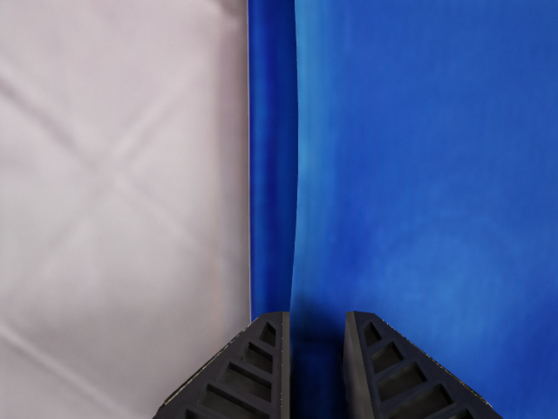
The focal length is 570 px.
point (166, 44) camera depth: 10 cm
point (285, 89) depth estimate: 9 cm
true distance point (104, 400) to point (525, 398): 8 cm
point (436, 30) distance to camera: 9 cm
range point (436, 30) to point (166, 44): 4 cm
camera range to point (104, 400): 11 cm
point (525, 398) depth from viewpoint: 10 cm
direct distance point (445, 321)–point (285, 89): 5 cm
